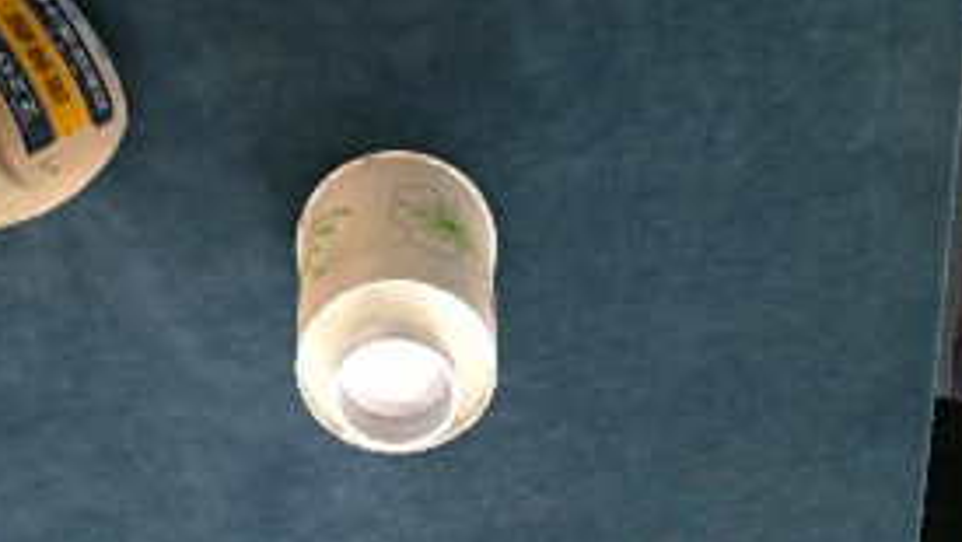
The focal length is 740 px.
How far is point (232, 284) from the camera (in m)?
0.279
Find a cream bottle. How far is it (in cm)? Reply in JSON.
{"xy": [36, 117], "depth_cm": 18.8}
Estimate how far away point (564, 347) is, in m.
0.292
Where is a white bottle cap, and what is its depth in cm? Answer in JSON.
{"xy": [400, 410], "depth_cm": 20.0}
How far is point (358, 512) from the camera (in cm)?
32.6
